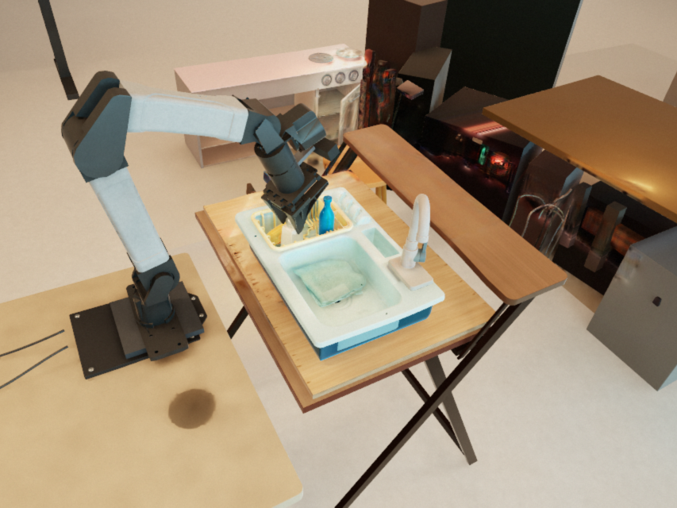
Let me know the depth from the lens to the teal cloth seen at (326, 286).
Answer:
102.1 cm
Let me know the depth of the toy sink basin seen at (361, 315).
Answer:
98.0 cm
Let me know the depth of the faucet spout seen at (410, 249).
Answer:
95.8 cm
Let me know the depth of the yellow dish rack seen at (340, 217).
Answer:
110.9 cm
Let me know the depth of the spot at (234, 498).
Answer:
76.4 cm
